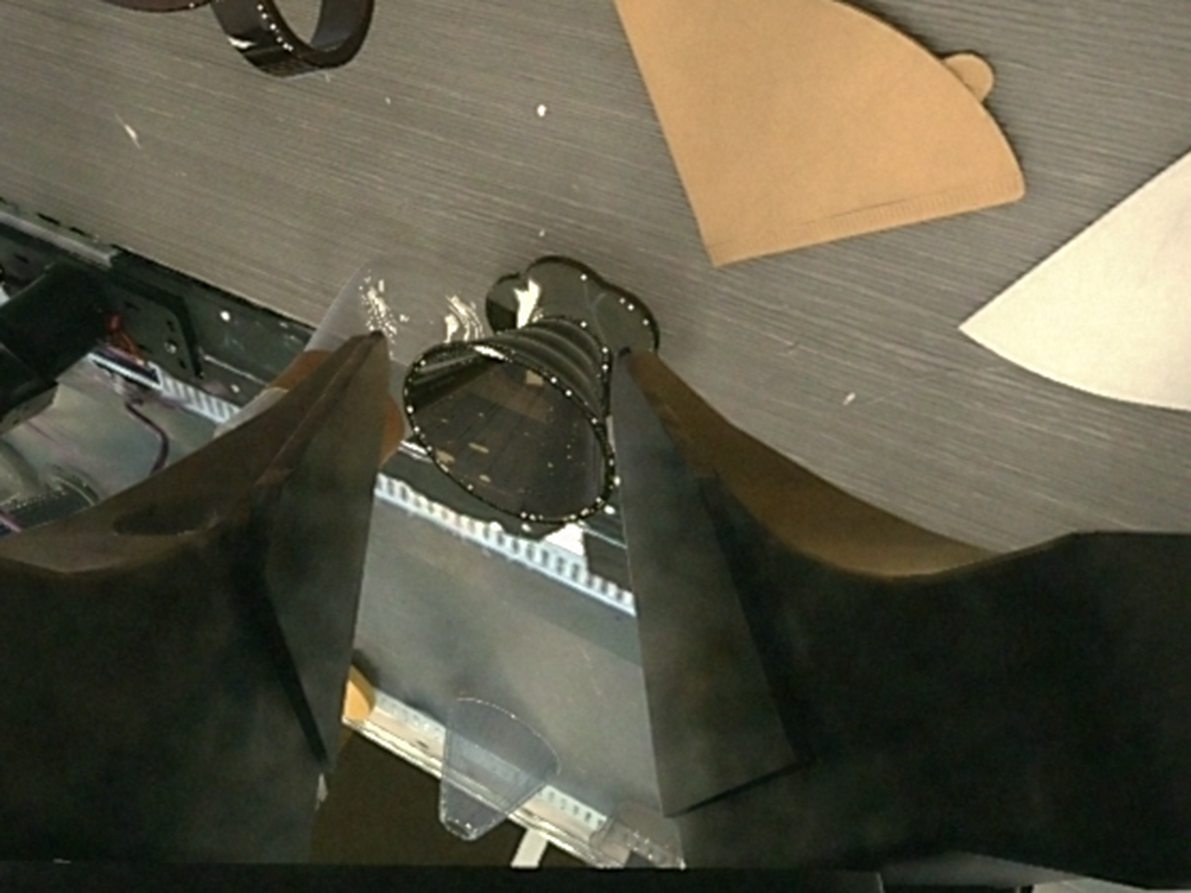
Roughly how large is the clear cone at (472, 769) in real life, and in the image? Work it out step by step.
Real size ≈ 9.9 cm
Edge pixels: (439, 803), (522, 720)
Size in pixels = √((522 − 439)² + (803 − 720)²) = 117 px
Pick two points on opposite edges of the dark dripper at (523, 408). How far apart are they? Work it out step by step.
Real size ≈ 12.2 cm
Edge pixels: (471, 494), (604, 279)
Size in pixels = √((604 − 471)² + (494 − 279)²) = 253 px
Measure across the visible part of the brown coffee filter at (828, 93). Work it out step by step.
Real size ≈ 11.1 cm
Edge pixels: (661, 130), (979, 60)
Size in pixels = √((979 − 661)² + (130 − 60)²) = 326 px
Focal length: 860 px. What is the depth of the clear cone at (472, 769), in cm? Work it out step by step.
Distance = focal length × real size ÷ size in pixels = 860 × 9.9 ÷ 117 = 72.8 cm
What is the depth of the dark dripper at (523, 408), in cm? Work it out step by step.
Distance = focal length × real size ÷ size in pixels = 860 × 12.2 ÷ 253 = 41.5 cm
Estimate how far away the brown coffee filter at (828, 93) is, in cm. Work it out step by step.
Distance = focal length × real size ÷ size in pixels = 860 × 11.1 ÷ 326 = 29.3 cm
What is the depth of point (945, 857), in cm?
5.0
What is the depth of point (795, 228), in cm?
34.5
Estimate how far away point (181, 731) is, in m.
0.066
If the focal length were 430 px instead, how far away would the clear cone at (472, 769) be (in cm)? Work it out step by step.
Distance = focal length × real size ÷ size in pixels = 430 × 9.9 ÷ 117 = 36.4 cm
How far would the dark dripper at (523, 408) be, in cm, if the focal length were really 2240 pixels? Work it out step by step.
Distance = focal length × real size ÷ size in pixels = 2240 × 12.2 ÷ 253 = 108.0 cm
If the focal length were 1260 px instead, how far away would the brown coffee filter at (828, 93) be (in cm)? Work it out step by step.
Distance = focal length × real size ÷ size in pixels = 1260 × 11.1 ÷ 326 = 42.9 cm
